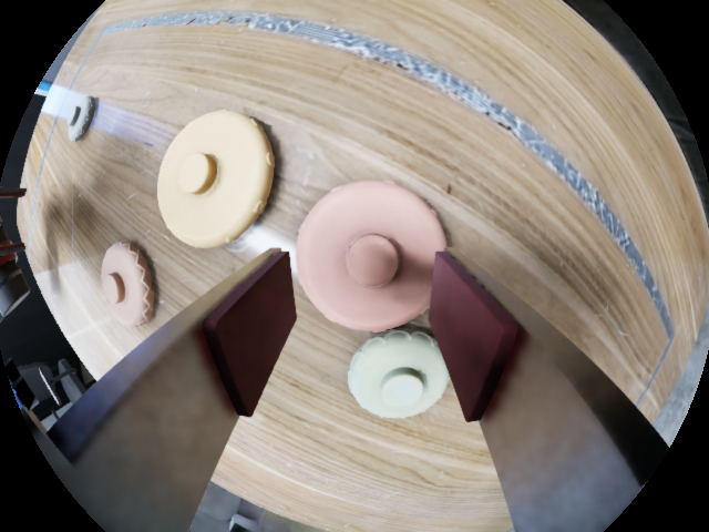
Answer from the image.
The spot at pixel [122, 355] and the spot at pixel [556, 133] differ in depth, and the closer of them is the spot at pixel [556, 133].
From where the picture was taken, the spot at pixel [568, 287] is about 14 cm away.
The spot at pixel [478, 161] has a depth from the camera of 14 cm.
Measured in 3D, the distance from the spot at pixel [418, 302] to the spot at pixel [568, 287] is 13 cm.
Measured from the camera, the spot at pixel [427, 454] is 17 cm away.
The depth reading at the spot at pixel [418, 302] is 13 cm.
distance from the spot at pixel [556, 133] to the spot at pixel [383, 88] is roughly 14 cm
